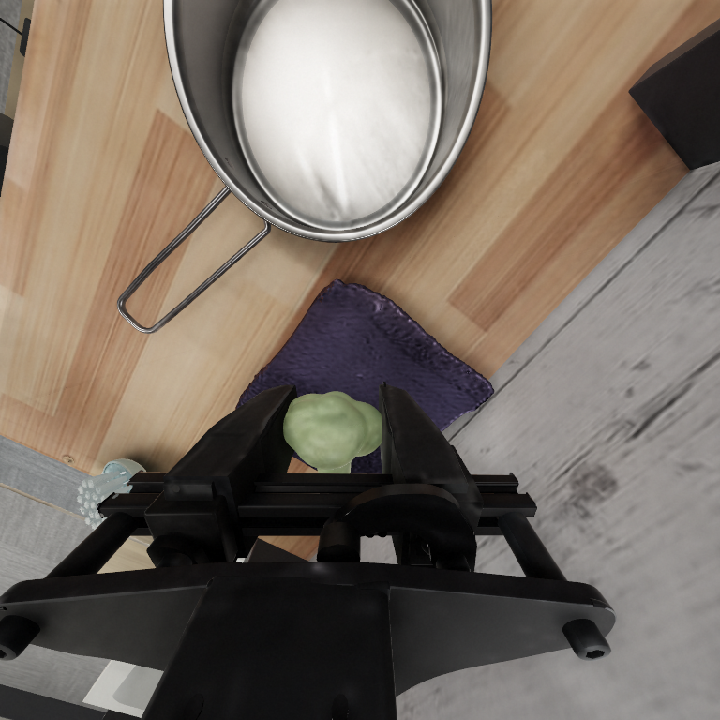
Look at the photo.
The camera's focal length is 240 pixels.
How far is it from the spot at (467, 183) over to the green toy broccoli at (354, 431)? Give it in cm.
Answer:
Roughly 11.9 centimeters
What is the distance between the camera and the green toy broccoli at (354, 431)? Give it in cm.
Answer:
Roughly 7.7 centimeters
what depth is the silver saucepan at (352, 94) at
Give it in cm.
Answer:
Roughly 9.8 centimeters
